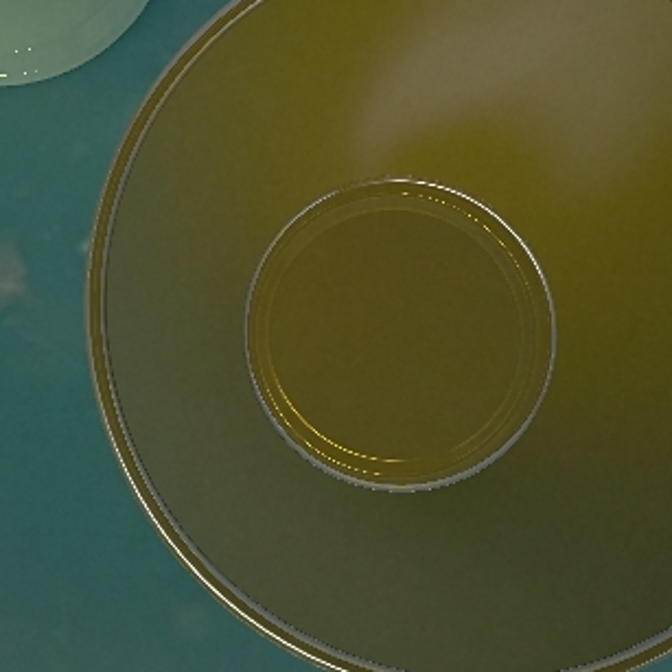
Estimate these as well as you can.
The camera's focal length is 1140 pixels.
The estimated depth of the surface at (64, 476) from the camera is 7 in.
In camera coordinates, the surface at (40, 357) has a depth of 7 in.
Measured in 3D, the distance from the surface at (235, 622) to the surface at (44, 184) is 3 in.
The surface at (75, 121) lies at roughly 7 in from the camera.
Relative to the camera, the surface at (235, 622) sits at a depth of 7 in.
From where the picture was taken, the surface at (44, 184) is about 7 in away.
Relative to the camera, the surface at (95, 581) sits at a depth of 7 in.
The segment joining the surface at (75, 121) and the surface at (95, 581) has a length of 3 in.
